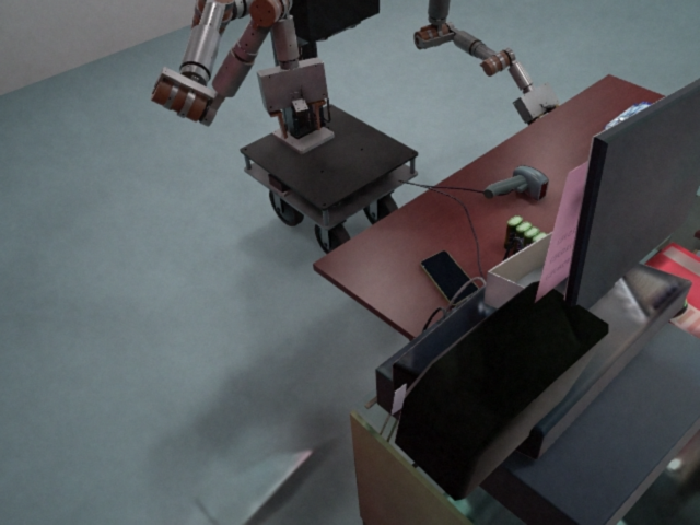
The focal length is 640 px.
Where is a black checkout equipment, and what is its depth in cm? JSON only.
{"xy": [502, 380], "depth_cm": 82.0}
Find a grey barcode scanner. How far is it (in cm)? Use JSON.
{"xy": [538, 189], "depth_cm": 158.1}
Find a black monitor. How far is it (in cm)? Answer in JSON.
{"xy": [608, 233], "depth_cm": 84.3}
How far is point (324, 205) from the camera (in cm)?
223.1
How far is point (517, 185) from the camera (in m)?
1.604
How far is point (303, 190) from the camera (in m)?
2.287
